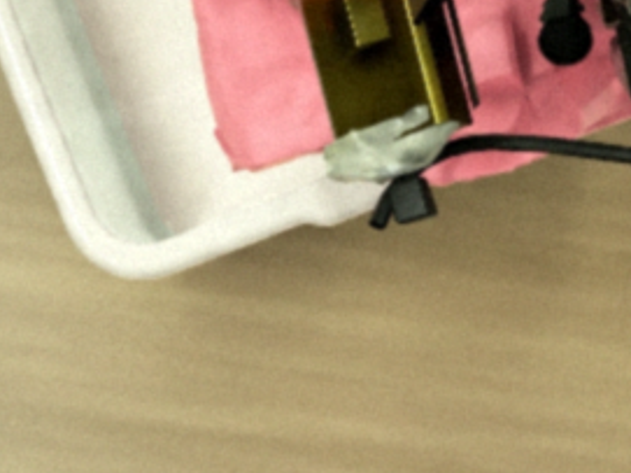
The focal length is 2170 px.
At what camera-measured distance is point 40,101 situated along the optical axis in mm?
891

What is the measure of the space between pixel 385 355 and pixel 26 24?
213mm

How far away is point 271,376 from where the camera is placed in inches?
38.05

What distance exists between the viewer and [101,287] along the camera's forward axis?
3.217 feet

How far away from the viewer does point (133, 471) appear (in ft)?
3.178

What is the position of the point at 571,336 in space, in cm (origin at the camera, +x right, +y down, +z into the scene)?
(11.3, 4.4, 95.3)

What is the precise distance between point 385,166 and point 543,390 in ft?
1.321

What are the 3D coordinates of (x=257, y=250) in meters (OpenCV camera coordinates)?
(-0.026, 0.006, 0.974)

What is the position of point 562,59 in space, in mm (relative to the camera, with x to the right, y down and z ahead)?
(57, -41, 501)

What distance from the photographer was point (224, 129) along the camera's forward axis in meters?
0.784

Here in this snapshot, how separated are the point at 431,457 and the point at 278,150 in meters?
0.239

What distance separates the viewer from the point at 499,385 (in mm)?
954

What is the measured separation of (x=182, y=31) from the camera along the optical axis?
988 millimetres

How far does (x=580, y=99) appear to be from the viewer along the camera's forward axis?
73.2cm

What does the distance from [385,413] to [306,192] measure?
0.133 metres

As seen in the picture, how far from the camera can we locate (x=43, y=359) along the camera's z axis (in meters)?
0.980

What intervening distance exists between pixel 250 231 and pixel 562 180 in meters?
0.163

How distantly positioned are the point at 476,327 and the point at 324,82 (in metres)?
0.398
